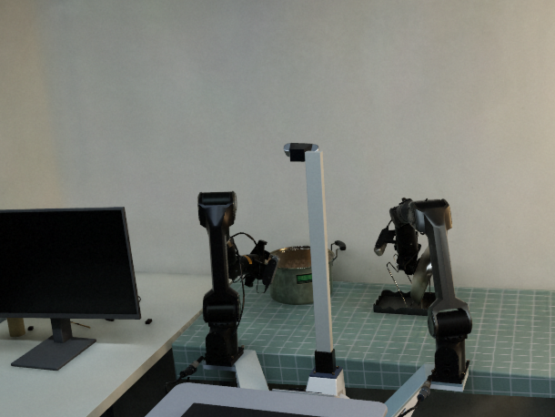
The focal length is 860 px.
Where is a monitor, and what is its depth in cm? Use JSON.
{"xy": [10, 268], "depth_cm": 242.3}
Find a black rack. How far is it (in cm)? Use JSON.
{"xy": [394, 305], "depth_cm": 262.1}
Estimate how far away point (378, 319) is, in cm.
253.4
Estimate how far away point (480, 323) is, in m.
2.451
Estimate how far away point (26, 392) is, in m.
2.219
